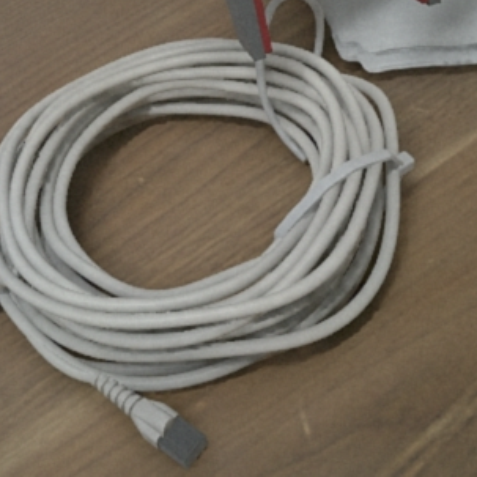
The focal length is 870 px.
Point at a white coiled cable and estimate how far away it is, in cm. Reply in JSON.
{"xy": [166, 325], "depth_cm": 29.2}
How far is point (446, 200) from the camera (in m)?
0.356
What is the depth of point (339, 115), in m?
0.343
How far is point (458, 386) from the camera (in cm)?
30.5
